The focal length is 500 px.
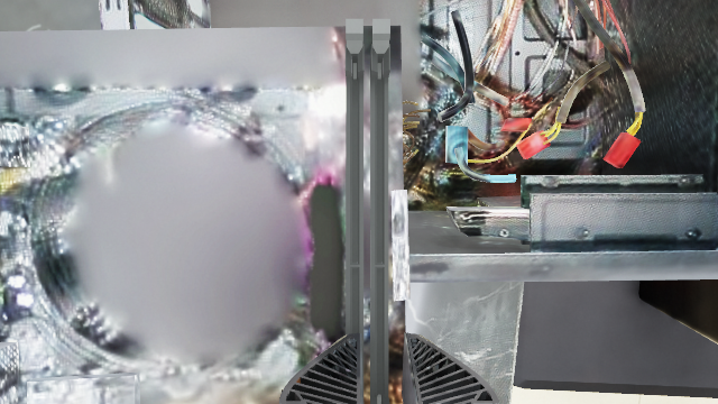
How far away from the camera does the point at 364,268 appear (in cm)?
19.5

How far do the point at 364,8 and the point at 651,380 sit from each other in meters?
1.010

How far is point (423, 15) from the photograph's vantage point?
0.410 metres

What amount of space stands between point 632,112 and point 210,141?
0.319 meters

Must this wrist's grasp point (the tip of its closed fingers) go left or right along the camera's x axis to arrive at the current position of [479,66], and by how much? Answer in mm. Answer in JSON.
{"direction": "right", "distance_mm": 92}

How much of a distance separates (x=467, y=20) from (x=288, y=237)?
29.4cm

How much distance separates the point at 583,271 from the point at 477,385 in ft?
0.433

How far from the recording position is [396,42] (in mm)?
195

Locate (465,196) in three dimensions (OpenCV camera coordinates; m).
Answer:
(0.091, -0.004, 0.426)

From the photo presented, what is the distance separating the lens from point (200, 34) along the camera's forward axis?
19.5cm

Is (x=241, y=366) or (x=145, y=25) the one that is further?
(x=145, y=25)

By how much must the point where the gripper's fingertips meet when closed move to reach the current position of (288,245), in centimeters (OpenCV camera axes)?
(-3.1, -4.5, 0.7)

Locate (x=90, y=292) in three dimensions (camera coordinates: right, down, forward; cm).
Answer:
(-10.5, 3.5, 19.5)

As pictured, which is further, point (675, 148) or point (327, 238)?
point (675, 148)

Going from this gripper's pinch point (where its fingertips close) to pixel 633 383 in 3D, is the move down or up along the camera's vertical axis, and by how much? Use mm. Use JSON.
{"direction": "down", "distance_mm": 314}

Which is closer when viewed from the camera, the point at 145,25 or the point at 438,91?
the point at 145,25

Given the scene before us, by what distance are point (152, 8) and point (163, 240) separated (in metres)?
0.180

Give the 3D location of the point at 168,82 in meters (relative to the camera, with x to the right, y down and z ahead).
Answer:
(-0.075, -0.047, 0.195)

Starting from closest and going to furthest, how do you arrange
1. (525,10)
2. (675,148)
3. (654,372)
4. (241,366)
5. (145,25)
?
(241,366) → (145,25) → (675,148) → (525,10) → (654,372)

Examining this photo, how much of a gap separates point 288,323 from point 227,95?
3.65 inches

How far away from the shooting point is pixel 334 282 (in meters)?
0.195

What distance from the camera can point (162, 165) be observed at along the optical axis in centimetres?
19.5

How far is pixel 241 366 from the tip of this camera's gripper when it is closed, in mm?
50

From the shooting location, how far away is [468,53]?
0.360 metres

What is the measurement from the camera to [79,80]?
195mm

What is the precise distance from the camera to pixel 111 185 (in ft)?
0.639

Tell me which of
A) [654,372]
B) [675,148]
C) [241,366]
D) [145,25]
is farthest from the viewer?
[654,372]
